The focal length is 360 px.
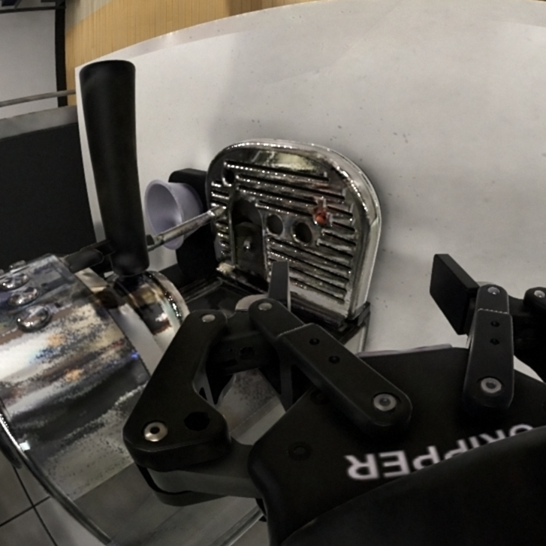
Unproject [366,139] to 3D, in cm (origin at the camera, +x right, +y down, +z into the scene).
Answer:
(7.7, -11.0, 27.4)

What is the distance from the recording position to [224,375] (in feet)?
0.386

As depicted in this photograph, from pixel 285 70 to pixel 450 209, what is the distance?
19.5 cm

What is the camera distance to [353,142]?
0.282 metres

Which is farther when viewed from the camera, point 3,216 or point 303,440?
point 3,216

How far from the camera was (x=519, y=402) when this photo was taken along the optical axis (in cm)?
6.9

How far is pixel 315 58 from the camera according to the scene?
27.0 cm

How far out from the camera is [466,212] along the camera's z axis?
0.243 meters

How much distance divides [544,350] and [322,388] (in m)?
0.095

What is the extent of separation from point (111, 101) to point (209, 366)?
134 millimetres

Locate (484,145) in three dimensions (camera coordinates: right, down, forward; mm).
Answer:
(152, -89, 213)

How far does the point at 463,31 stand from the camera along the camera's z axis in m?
0.185

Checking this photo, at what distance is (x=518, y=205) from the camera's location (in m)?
0.213

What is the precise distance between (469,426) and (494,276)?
22.4 cm

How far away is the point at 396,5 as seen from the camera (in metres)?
0.206

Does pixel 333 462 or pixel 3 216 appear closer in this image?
pixel 333 462
